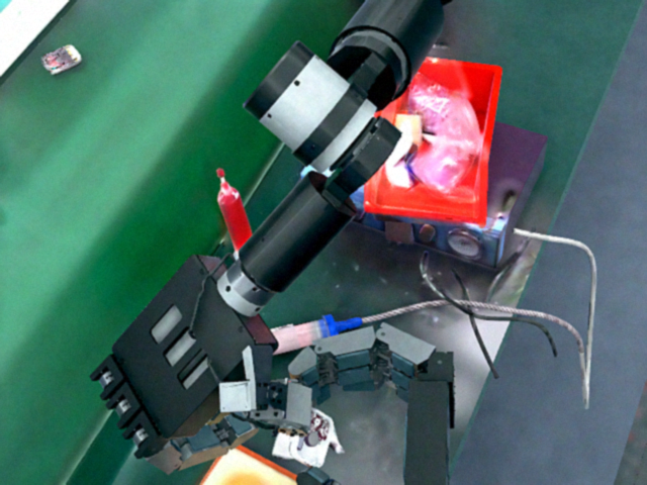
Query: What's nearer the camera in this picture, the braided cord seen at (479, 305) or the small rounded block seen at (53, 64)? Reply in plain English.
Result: It's the braided cord.
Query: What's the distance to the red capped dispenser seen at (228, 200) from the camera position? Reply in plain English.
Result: Roughly 1.2 meters.
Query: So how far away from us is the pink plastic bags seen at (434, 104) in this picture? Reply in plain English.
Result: It's about 1.3 meters away.
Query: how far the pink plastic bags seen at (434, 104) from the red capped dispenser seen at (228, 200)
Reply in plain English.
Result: 0.3 meters or so.
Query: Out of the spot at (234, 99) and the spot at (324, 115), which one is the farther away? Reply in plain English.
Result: The spot at (234, 99) is further.
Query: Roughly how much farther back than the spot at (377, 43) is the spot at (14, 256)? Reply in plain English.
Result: The spot at (14, 256) sits 0.5 meters further back.
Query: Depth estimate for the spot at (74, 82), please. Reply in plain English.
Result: The spot at (74, 82) sits about 1.5 meters away.
